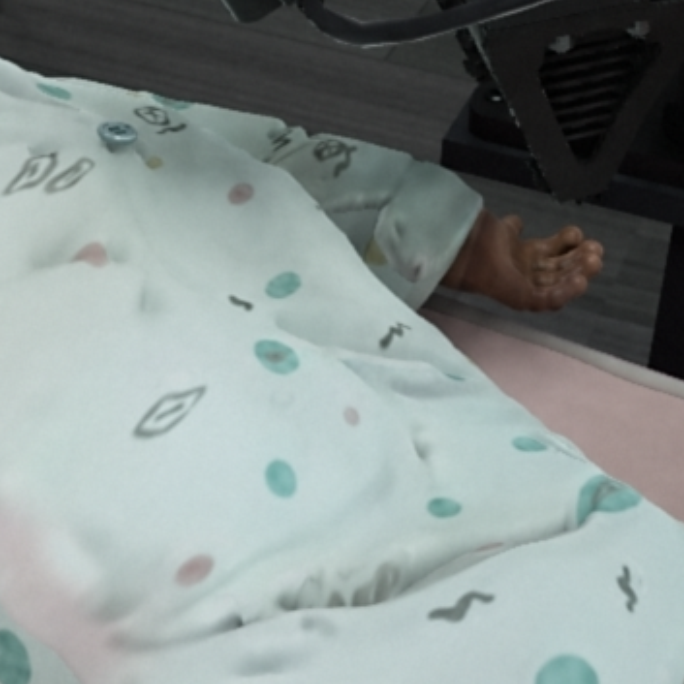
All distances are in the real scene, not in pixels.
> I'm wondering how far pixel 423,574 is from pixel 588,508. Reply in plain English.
Approximately 0.046 metres.
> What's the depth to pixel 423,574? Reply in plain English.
It's 0.479 metres away.
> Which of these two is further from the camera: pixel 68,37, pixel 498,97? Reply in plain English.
pixel 68,37
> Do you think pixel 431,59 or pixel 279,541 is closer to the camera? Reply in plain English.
Pixel 279,541.
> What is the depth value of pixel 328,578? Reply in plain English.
It's roughly 0.468 metres from the lens.
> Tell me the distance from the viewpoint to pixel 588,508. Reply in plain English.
0.494 metres from the camera.
